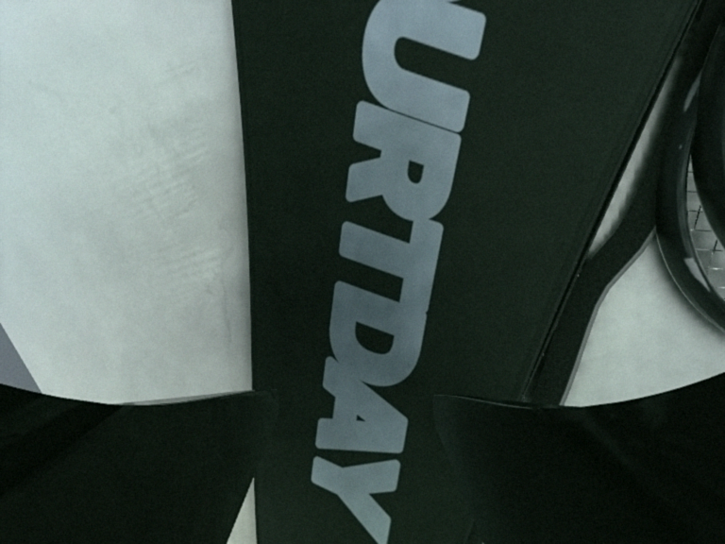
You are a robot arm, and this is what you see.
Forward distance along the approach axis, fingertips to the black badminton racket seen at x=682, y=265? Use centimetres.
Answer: 1.7 cm.
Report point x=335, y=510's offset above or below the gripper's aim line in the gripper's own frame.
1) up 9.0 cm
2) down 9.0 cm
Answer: 2
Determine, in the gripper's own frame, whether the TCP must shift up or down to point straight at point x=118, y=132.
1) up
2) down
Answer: 1
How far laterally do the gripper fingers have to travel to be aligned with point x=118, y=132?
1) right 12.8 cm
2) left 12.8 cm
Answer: 2
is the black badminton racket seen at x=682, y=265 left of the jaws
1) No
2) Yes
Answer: 1
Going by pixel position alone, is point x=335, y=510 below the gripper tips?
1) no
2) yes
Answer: 2
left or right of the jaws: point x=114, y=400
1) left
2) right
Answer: 1
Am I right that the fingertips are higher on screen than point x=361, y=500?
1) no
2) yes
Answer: 2
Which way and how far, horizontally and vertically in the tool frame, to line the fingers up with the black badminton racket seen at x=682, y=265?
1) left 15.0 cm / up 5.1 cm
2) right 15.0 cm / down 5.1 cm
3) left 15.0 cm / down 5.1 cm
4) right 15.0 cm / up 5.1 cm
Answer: 4
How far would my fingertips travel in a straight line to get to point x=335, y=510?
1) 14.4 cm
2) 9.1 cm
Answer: 2
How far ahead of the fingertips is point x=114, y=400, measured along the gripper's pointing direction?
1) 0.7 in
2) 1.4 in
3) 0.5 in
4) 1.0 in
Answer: 2
